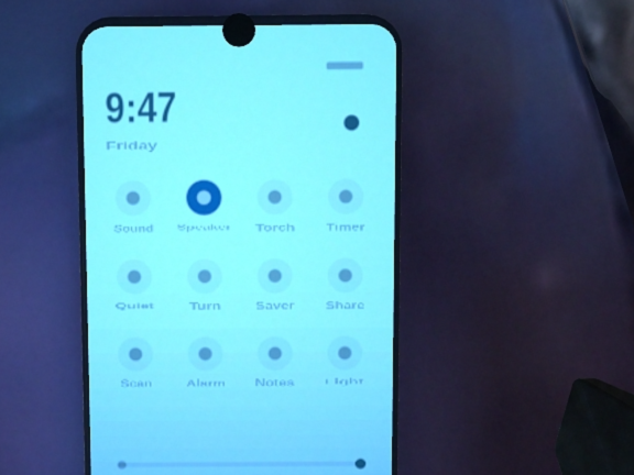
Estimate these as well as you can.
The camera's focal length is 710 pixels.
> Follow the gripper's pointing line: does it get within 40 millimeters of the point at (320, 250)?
yes
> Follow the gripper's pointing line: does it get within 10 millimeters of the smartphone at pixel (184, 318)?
no
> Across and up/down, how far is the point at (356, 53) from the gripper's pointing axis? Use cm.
right by 2 centimeters and up by 4 centimeters
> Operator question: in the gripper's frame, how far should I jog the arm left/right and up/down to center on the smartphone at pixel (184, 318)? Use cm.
left by 1 centimeter / down by 2 centimeters
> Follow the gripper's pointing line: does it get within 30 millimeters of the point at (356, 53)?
no
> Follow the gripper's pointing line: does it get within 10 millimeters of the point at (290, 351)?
no
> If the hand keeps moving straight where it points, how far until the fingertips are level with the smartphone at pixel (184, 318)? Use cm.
approximately 5 centimeters
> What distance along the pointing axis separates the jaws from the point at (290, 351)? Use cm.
approximately 5 centimeters
